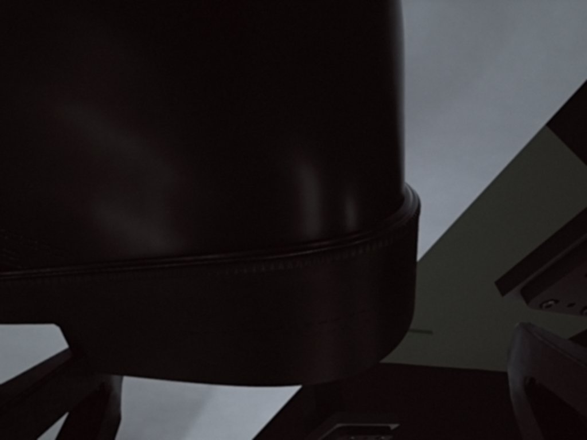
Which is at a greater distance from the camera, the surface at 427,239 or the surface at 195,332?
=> surface at 427,239
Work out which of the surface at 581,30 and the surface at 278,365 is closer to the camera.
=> surface at 278,365
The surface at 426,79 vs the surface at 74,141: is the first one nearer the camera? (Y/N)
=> N
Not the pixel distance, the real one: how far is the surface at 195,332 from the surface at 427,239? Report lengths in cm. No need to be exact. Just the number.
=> 19
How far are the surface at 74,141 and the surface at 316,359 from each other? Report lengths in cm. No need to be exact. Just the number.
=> 6
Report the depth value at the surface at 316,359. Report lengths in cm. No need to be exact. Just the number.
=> 8
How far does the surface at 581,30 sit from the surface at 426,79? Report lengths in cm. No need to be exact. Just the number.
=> 6
